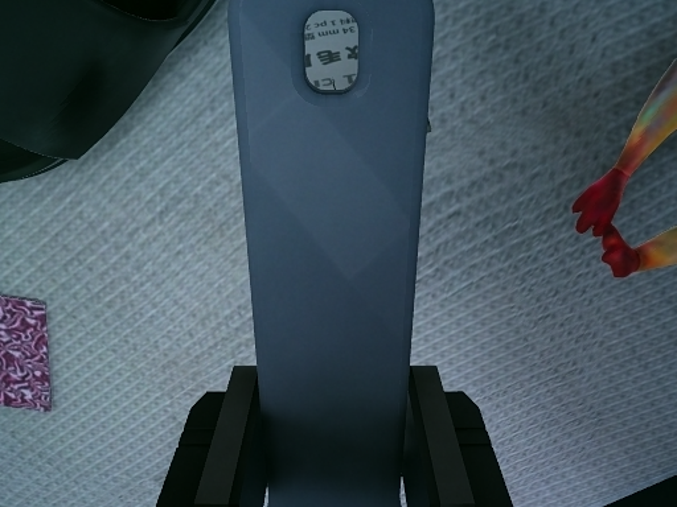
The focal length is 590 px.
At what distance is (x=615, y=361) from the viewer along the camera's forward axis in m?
0.371

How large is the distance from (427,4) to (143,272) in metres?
0.313

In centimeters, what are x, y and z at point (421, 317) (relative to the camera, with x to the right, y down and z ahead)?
(5.0, 3.9, 36.2)

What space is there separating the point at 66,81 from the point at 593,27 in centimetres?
24.2

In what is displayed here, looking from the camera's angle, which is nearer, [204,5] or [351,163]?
[351,163]

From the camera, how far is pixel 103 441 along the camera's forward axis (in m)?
0.418

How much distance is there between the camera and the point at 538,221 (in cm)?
33.1

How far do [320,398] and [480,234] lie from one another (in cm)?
24.9

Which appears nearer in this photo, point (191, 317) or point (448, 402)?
point (448, 402)

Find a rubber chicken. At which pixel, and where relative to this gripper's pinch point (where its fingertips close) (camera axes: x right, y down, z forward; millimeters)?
(627,258), offset (122, -32, 131)

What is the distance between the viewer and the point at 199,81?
0.997ft

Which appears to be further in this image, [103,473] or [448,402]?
[103,473]

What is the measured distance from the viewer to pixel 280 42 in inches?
2.96

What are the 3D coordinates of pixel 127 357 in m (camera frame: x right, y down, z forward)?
(-0.136, 0.067, 0.384)

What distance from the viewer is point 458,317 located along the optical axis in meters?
0.361

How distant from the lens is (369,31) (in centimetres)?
7.4

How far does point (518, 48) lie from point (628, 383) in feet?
0.737

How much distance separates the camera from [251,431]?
100mm
